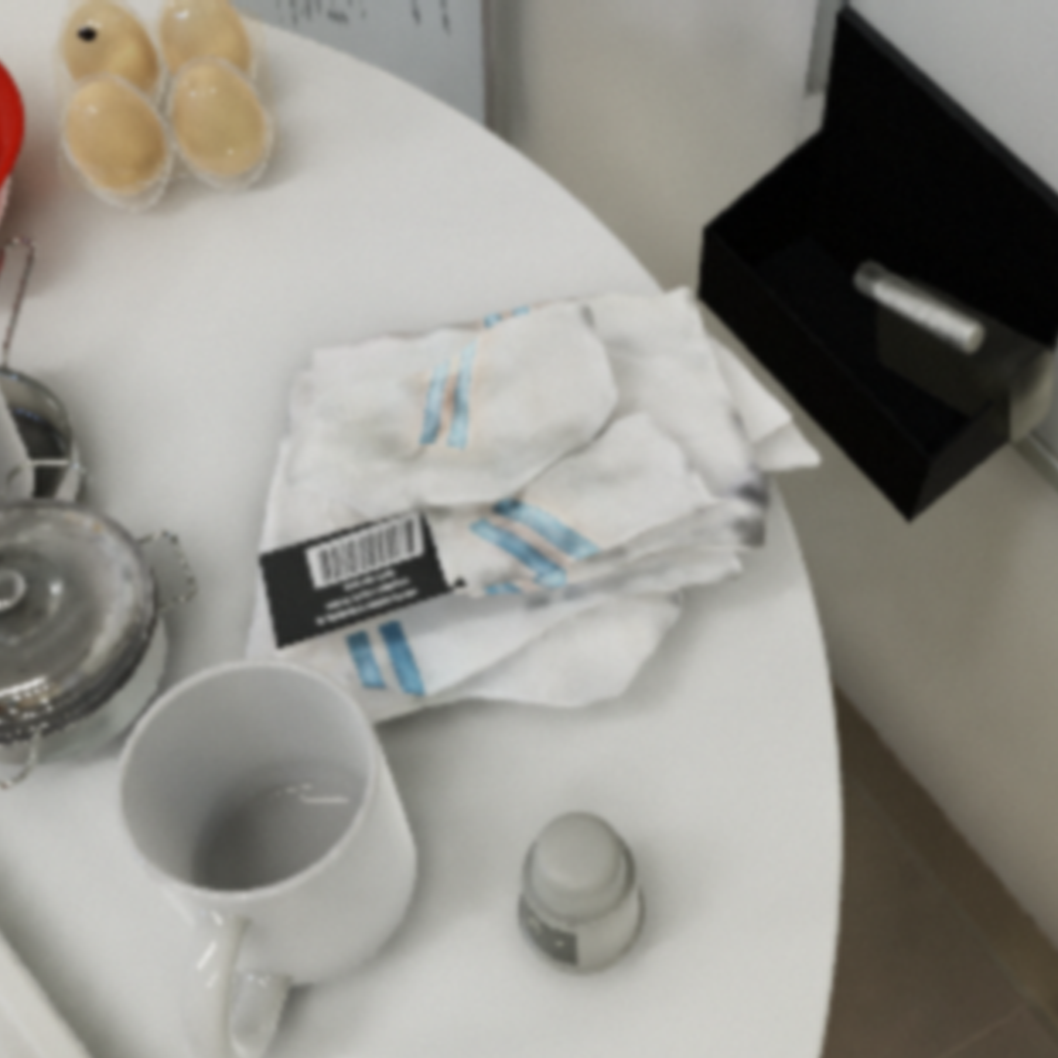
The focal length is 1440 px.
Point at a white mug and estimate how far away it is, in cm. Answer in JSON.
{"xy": [298, 834], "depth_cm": 53.0}
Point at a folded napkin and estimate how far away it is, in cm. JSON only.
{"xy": [544, 534], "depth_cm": 53.8}
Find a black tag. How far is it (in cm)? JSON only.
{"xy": [336, 581], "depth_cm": 53.6}
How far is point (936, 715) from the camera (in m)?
1.156
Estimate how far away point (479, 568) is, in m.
0.530
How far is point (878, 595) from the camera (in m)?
1.137
